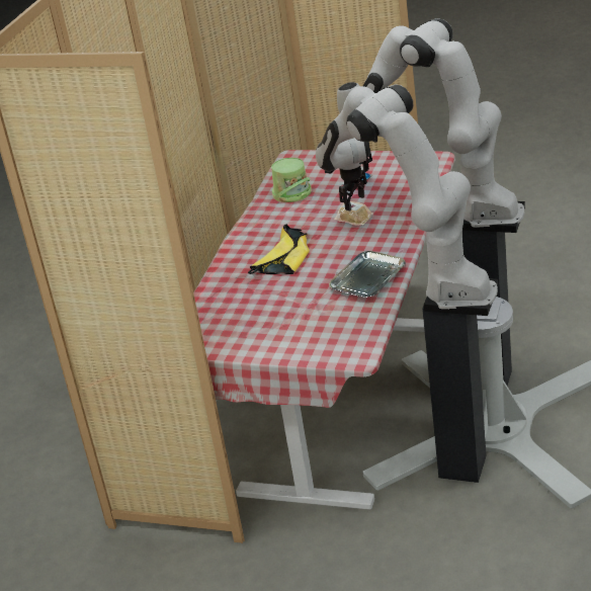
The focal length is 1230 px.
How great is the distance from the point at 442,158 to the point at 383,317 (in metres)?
1.067

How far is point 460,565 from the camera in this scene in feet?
12.945

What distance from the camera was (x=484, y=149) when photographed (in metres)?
4.160

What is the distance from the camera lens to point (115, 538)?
426.4 centimetres

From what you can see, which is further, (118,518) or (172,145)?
(172,145)

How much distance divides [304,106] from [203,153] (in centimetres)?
60.3

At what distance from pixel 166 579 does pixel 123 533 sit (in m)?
0.290

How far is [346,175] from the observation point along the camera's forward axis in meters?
4.240

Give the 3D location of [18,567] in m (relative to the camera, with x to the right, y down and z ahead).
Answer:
(-0.941, 0.924, 4.213)

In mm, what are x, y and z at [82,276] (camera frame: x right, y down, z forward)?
(-642, -56, 3726)

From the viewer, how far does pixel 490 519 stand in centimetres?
409.6

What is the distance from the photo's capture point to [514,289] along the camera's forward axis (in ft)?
17.059

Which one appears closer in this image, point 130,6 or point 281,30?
point 130,6

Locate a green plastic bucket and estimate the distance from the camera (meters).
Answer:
[284, 171], 4.561 meters

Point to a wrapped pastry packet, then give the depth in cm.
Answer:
(363, 215), 439.7 cm

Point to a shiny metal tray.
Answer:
[372,279]

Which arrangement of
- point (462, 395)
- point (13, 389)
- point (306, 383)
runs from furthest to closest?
point (13, 389) > point (462, 395) > point (306, 383)

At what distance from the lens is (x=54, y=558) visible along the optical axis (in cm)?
422.6

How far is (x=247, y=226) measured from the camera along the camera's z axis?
14.743 ft

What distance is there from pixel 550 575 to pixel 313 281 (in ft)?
3.959
